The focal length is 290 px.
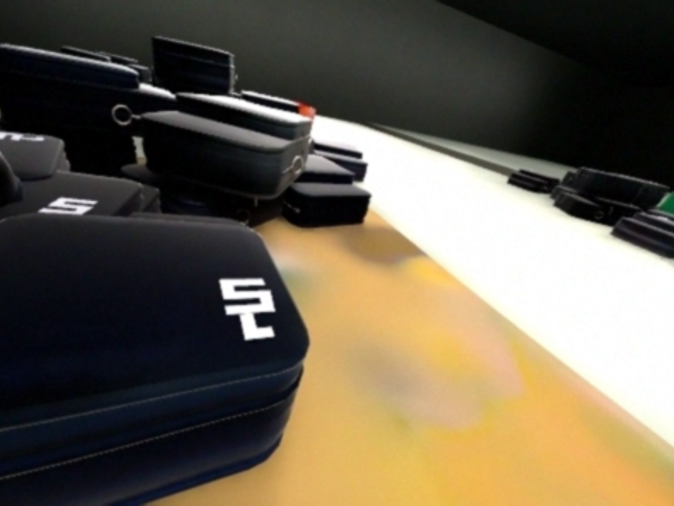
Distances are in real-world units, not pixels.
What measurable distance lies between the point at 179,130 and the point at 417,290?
0.893ft

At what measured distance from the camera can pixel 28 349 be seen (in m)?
0.08

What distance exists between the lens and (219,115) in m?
0.27

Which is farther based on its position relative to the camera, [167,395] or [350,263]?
[350,263]

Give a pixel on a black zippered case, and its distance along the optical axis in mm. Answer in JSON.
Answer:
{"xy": [270, 149], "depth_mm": 236}

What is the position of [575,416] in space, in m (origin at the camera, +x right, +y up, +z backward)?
(0.163, -0.114, -0.219)

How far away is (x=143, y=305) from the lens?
0.11 m

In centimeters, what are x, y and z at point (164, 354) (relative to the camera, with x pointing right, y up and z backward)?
(-5.9, -3.4, -9.3)

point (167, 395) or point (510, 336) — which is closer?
point (167, 395)

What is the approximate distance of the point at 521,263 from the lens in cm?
48.3

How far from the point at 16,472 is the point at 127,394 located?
0.111 feet

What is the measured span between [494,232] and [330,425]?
21.91 inches

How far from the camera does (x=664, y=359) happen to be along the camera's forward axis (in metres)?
0.33

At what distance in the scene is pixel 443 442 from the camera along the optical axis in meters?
0.17

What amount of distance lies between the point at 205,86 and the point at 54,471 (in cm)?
59.2

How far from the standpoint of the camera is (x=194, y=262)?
0.14m

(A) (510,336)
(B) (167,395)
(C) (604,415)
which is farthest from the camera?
(A) (510,336)

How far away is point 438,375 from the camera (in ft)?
0.72
